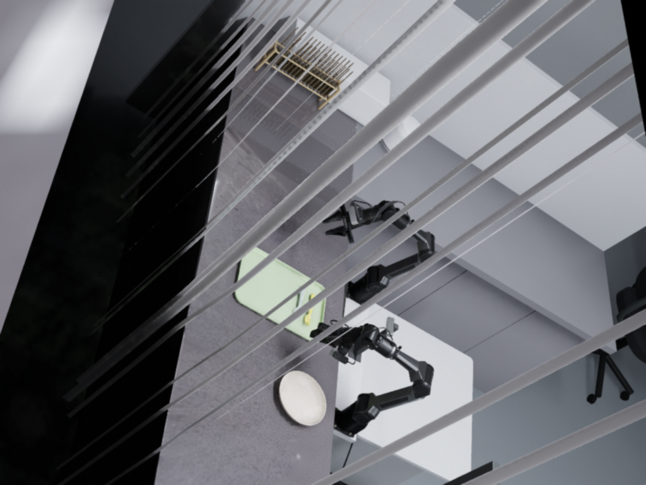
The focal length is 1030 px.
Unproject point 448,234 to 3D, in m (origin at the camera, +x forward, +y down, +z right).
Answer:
(4.547, -0.035, 0.554)

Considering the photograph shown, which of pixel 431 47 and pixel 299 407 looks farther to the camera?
pixel 431 47

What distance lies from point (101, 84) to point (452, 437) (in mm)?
2268

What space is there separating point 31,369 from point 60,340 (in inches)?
7.11

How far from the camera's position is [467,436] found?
13.455 ft

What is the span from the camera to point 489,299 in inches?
192.64

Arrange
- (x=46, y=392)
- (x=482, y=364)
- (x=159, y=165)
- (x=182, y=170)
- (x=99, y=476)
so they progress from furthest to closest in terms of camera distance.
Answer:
(x=482, y=364), (x=159, y=165), (x=182, y=170), (x=46, y=392), (x=99, y=476)

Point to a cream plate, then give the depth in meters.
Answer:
[299,397], 3.493 meters

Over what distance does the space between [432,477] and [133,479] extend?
210.6 cm

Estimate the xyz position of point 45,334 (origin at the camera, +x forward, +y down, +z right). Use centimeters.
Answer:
(394.3, 35.0, -106.0)

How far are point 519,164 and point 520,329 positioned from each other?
80.7cm

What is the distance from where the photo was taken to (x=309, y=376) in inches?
139.22

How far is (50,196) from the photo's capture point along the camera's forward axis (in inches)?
168.65

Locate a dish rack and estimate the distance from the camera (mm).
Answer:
[310,77], 4255 mm

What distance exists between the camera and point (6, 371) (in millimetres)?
3762

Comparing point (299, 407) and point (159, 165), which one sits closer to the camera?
point (299, 407)

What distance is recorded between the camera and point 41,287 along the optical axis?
13.242ft

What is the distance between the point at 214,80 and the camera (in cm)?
443.2

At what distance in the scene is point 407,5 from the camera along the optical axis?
14.123ft
